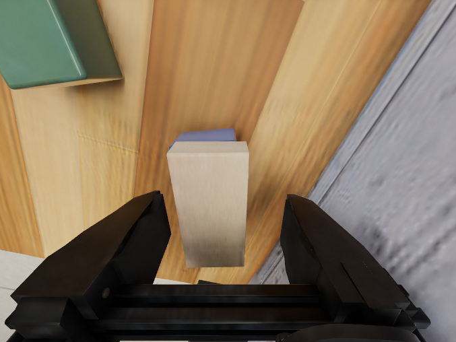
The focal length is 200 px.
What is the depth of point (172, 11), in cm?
8.2
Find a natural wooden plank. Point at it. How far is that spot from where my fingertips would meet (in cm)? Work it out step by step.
Where the fingertips would meet: pixel (225, 214), depth ~ 8.8 cm
Natural wooden plank: pixel (207, 226), depth ~ 8.5 cm
Ahead = object depth - fingertip depth = 8.5 - 8.8 = -0.3 cm
Right of the fingertips ~ -0.8 cm
Down from the fingertips ~ 0.5 cm
Total distance = sqrt(ahead**2 + right**2 + down**2) = sqrt((-0.3)**2 + (-0.8)**2 + 0.5**2) = 1.0 cm
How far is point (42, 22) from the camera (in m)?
0.060
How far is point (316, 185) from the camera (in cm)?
12.4
